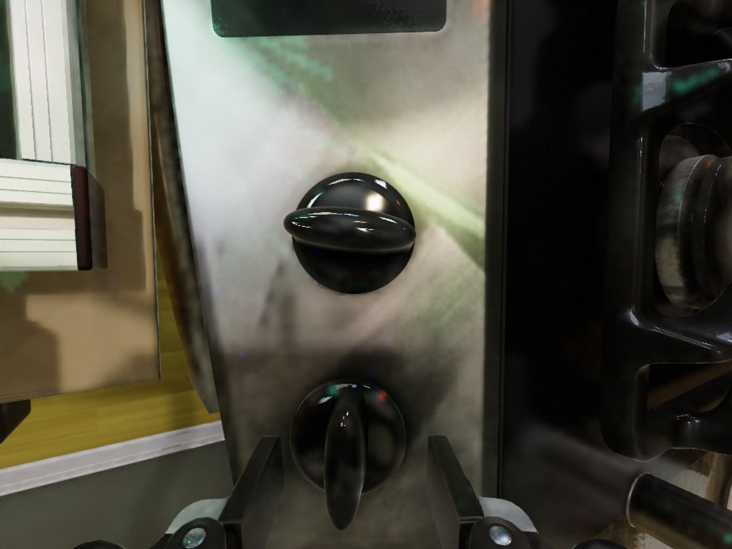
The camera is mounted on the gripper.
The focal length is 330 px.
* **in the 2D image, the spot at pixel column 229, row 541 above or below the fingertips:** Below.
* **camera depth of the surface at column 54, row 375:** 14.9 centimetres.
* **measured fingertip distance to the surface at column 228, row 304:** 7.5 centimetres.
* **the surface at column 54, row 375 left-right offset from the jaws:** Left by 13.4 centimetres.
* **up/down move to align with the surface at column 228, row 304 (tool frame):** Up by 5.1 centimetres.
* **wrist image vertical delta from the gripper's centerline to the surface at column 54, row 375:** Up by 1.7 centimetres.
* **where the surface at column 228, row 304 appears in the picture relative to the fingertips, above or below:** Above.
